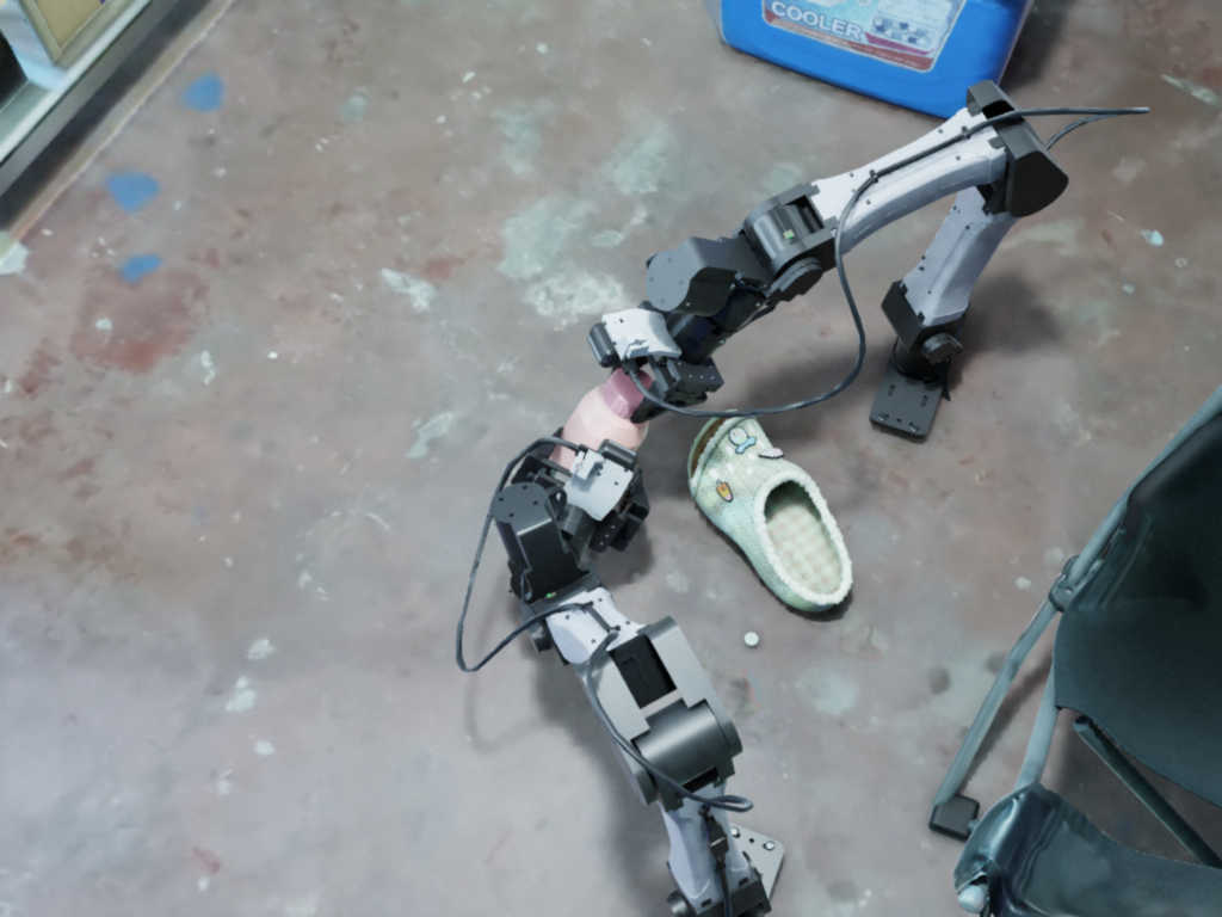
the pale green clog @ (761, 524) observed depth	1.63 meters
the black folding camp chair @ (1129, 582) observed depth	1.35 meters
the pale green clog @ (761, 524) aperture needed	0.11 meters
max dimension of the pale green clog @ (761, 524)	0.26 meters
